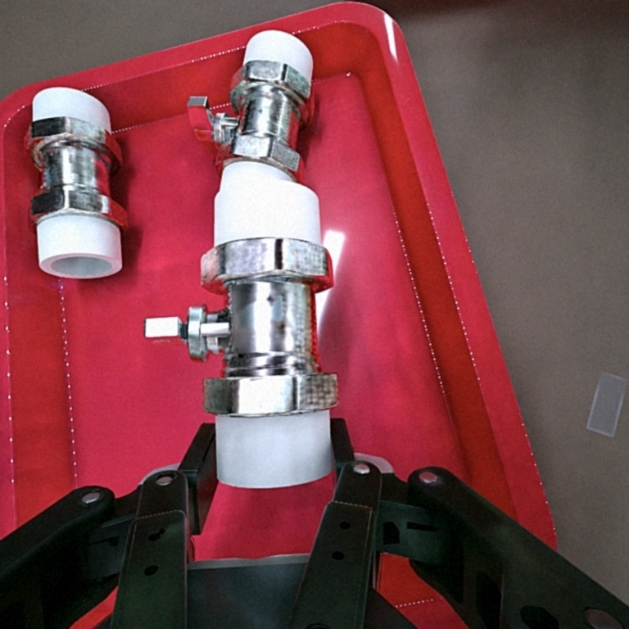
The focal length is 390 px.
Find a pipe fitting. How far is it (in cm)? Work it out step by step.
Position in the image: (264, 266)
Endpoints: (232, 184), (248, 488)
Size in the image = √((248 - 232)² + (488 - 184)²) = 304 px
True size ≈ 10.1 cm
Depth = focal length · true size / size in the image = 390 · 10.1 / 304 = 13.0 cm
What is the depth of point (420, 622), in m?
0.170
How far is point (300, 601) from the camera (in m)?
0.067
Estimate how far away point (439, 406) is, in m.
0.214
